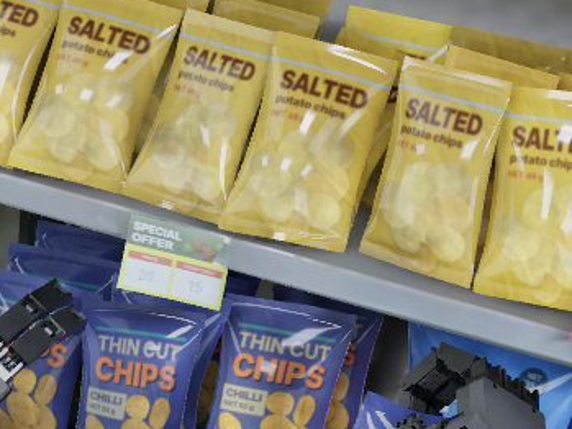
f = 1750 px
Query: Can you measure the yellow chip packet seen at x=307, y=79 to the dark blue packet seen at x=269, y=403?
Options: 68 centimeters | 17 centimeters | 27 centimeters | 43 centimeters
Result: 43 centimeters
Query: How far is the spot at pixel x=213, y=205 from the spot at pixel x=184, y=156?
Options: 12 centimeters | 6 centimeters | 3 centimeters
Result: 6 centimeters
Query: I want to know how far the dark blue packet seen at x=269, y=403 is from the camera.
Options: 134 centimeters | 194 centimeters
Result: 194 centimeters
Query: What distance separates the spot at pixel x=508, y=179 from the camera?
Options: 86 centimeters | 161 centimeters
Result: 161 centimeters
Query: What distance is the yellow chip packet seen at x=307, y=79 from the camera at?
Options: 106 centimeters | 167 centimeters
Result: 167 centimeters
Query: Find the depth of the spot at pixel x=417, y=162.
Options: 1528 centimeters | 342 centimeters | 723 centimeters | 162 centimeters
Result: 162 centimeters
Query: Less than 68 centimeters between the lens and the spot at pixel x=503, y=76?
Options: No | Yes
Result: No
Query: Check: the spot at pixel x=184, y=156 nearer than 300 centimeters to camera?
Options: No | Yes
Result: Yes
